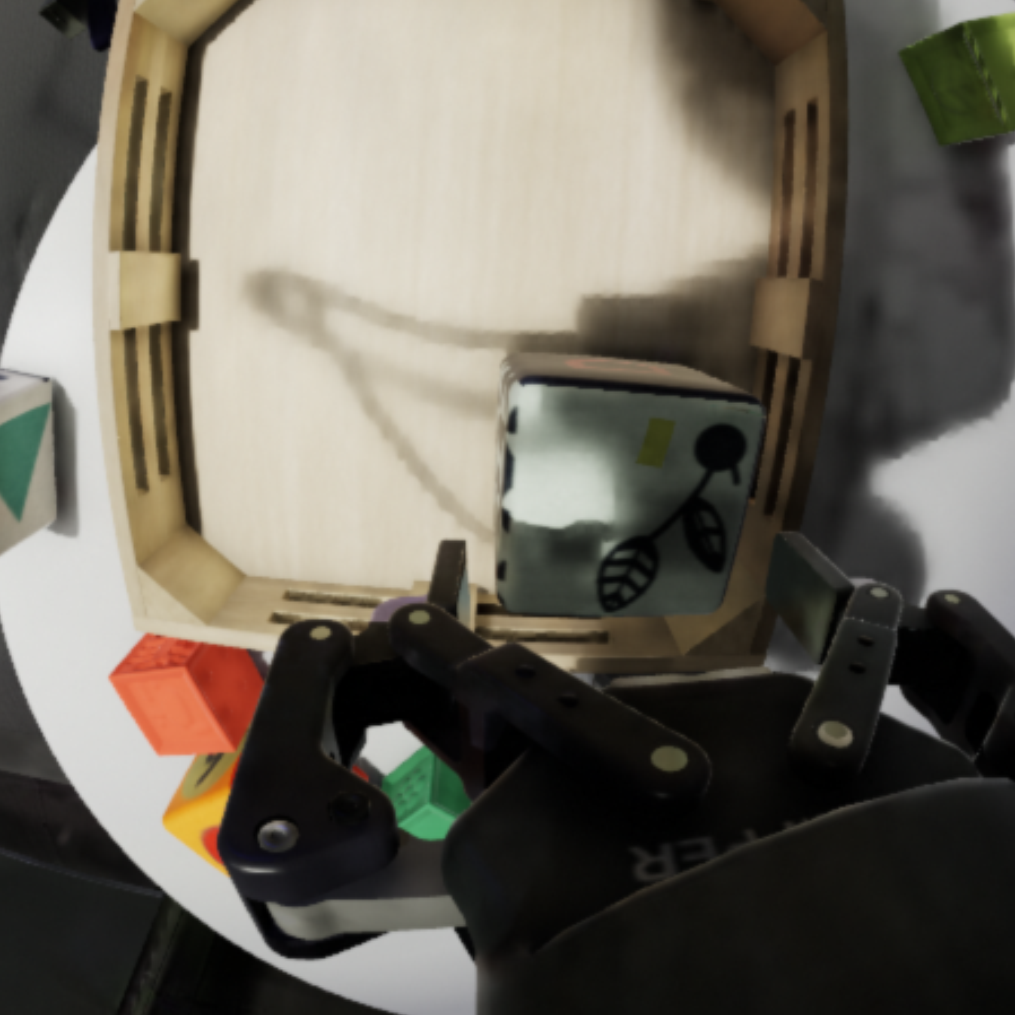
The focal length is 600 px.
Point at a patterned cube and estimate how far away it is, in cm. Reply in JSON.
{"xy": [640, 473], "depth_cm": 17.7}
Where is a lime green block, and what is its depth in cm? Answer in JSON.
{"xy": [966, 68], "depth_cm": 16.9}
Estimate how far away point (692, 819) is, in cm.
6.6
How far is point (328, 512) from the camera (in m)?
0.265
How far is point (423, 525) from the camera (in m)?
0.267
